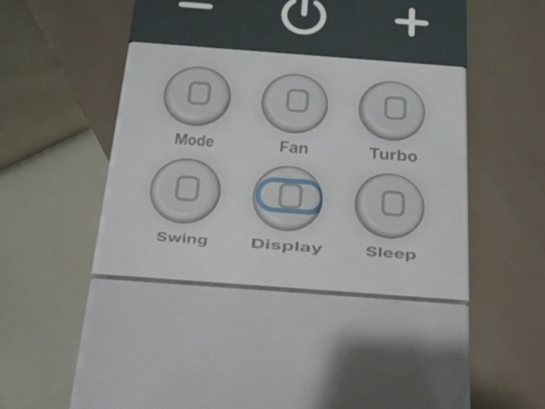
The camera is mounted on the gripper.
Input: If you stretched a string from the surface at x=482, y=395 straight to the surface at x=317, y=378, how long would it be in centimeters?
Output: 7.7 cm
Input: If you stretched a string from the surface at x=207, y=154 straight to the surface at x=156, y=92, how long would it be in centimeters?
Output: 1.3 cm
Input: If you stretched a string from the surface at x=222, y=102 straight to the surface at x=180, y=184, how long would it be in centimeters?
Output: 1.5 cm
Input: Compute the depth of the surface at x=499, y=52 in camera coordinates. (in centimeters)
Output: 18.8 cm
